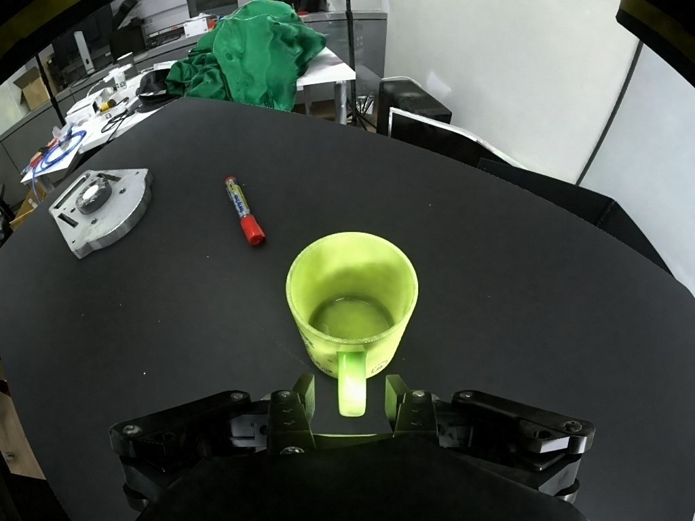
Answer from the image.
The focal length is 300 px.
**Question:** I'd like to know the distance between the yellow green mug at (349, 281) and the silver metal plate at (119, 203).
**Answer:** 38.3 cm

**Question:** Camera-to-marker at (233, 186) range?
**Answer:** 37.1 cm

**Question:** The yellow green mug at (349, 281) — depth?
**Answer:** 26.5 cm

